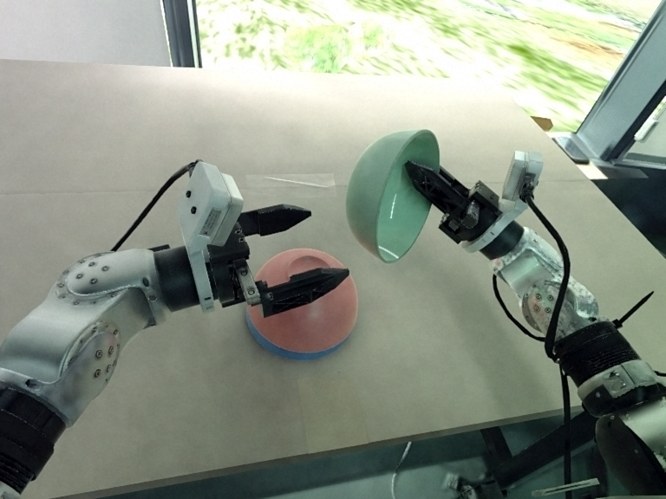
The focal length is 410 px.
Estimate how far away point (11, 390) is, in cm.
22.8
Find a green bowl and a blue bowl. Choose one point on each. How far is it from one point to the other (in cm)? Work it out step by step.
Green bowl: at (381, 215), depth ~ 46.1 cm
Blue bowl: at (257, 334), depth ~ 46.8 cm
Offset in the image plane ~ 19.4 cm
Depth offset = 46.8 - 46.1 = 0.7 cm
Total distance = sqrt(offset in the image plane**2 + depth offset**2) = sqrt(19.4**2 + 0.7**2) = 19.4 cm
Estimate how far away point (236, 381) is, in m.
0.44
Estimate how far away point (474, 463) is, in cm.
116.5
